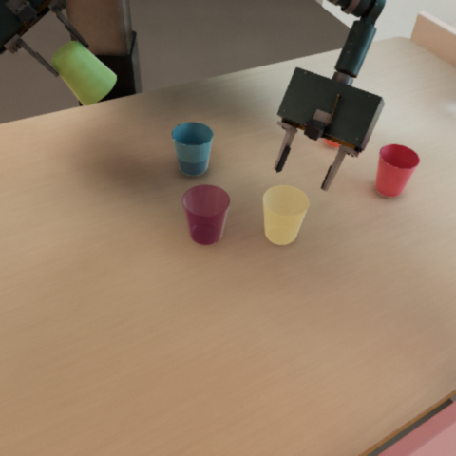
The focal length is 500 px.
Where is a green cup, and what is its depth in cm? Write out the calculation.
Position in the image: (84, 85)
Endpoints: (68, 86), (96, 57)
Apparent span = sqrt((96 - 68)^2 + (86 - 57)^2) = 40 px
True span: about 6.6 cm
Depth = focal length * true span / apparent span = 500 * 6.6 / 40 = 82.5 cm
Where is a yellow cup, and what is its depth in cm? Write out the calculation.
Position in the image: (290, 202)
Endpoints: (285, 185), (285, 244)
Apparent span = 244 - 185 = 59 px
True span: about 10.2 cm
Depth = focal length * true span / apparent span = 500 * 10.2 / 59 = 86.4 cm
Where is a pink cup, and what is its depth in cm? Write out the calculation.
Position in the image: (390, 178)
Endpoints: (379, 192), (405, 146)
Apparent span = sqrt((405 - 379)^2 + (192 - 146)^2) = 53 px
True span: about 10.2 cm
Depth = focal length * true span / apparent span = 500 * 10.2 / 53 = 96.2 cm
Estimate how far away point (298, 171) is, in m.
1.022
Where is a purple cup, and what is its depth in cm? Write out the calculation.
Position in the image: (210, 226)
Endpoints: (206, 184), (206, 244)
Apparent span = 244 - 184 = 60 px
True span: about 10.2 cm
Depth = focal length * true span / apparent span = 500 * 10.2 / 60 = 85.0 cm
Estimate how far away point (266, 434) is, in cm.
64.2
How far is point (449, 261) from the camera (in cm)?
88.5
